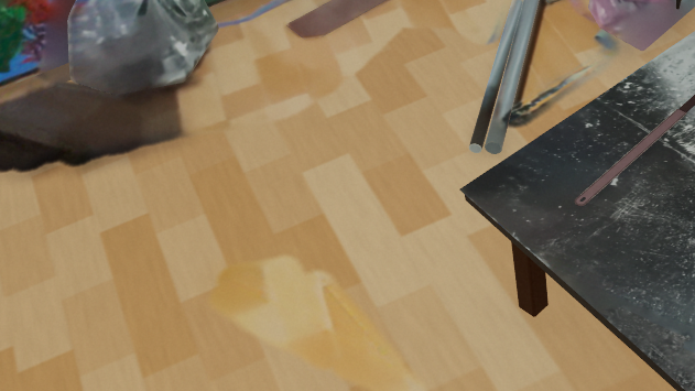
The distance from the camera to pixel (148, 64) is 1.86 m.
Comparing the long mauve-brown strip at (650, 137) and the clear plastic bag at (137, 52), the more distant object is the clear plastic bag.
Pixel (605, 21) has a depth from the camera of 1.70 m.
